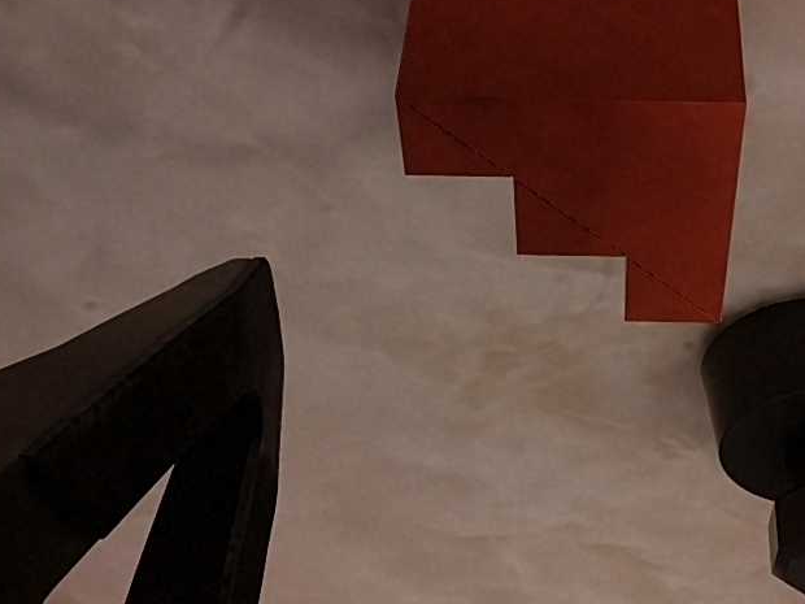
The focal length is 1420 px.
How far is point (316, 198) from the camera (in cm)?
25.3
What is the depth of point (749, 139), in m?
0.241
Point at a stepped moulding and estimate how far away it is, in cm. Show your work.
Pixel: (548, 52)
Opposite edges: (396, 89), (746, 89)
Span in the image = 746 - 396 = 350 px
True span: about 4.0 cm
Depth = focal length * true span / span in the image = 1420 * 4.0 / 350 = 16.2 cm
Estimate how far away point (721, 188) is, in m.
0.171
